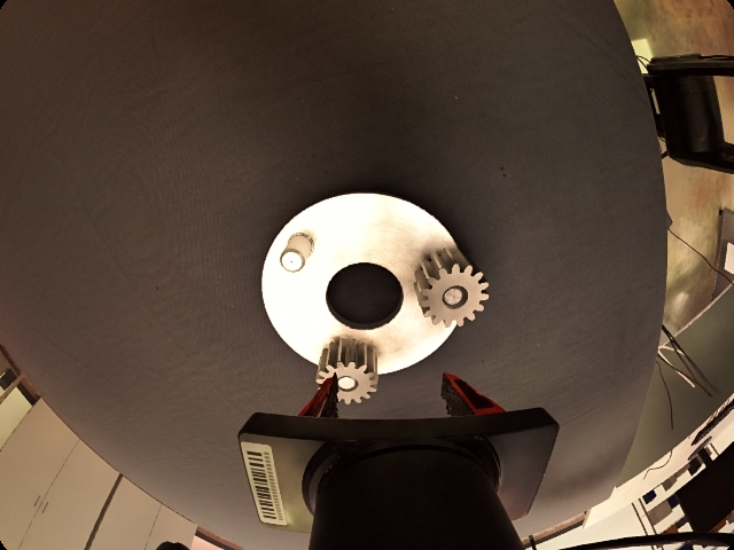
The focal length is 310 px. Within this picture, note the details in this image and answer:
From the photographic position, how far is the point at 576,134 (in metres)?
0.161

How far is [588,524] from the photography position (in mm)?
1009

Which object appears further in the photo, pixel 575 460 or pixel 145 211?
pixel 575 460

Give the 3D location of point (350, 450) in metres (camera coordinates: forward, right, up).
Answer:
(0.081, -0.005, -0.051)

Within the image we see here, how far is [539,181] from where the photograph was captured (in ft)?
0.579

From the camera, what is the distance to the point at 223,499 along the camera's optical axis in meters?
0.376

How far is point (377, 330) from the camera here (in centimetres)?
21.5

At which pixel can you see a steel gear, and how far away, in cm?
(429, 285), 17.4 cm

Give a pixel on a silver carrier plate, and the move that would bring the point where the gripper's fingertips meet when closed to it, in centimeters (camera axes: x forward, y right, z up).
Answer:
(306, 314), offset (3.4, -5.5, 3.4)

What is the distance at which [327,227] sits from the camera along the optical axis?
183 millimetres

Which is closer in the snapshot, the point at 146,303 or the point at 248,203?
the point at 248,203

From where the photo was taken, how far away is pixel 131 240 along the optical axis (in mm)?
192

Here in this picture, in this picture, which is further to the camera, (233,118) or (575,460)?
(575,460)

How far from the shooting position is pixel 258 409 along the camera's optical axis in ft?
0.871

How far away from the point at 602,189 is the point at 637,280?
0.103m

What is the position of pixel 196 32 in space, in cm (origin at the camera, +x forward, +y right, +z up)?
(13.3, -10.6, 15.2)

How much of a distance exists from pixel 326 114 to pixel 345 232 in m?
0.071

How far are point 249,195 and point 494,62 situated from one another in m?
0.172

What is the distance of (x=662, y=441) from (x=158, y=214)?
54.56 inches
